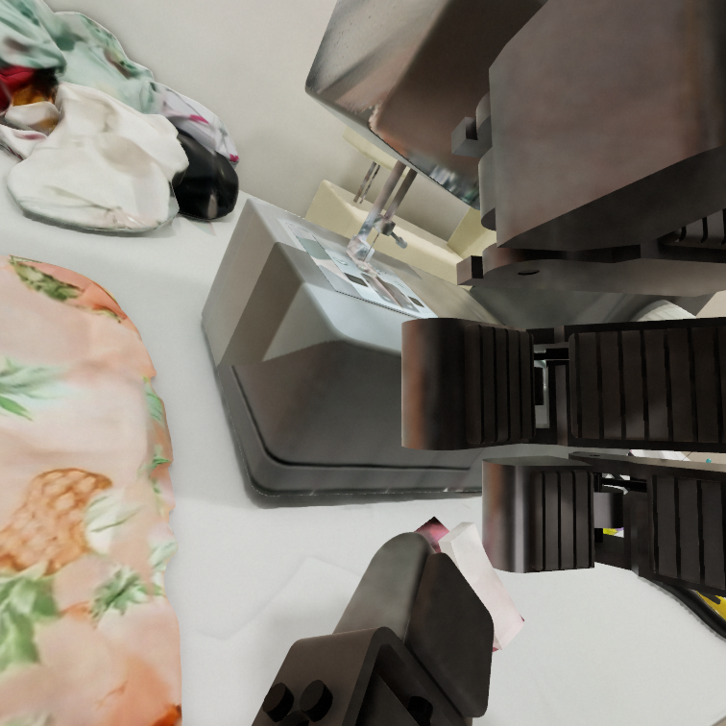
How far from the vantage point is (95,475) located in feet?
0.579

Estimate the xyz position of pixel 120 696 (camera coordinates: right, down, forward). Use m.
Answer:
(-0.072, 0.099, 0.128)

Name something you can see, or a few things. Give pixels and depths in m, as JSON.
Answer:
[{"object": "white crumpled cloth", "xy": [117, 155], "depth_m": 0.382}]

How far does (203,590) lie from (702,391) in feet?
0.580

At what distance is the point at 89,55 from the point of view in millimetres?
486

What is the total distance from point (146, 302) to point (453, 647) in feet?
1.002

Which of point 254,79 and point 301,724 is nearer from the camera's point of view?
point 301,724

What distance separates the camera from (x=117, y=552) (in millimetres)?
159

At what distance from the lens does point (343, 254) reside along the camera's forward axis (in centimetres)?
28.2

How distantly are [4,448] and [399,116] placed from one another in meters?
0.208

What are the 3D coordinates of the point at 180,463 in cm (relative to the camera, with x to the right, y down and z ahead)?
(-9.0, 4.9, 21.3)

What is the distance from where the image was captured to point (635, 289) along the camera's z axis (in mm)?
75

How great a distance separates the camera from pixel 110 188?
364 millimetres

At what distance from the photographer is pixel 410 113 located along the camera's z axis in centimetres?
18.9

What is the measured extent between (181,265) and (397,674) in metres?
0.379

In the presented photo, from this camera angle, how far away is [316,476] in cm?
21.7

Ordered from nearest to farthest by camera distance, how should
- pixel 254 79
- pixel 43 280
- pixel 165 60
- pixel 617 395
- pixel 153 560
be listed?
1. pixel 617 395
2. pixel 153 560
3. pixel 43 280
4. pixel 165 60
5. pixel 254 79

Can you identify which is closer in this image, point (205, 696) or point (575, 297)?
point (205, 696)
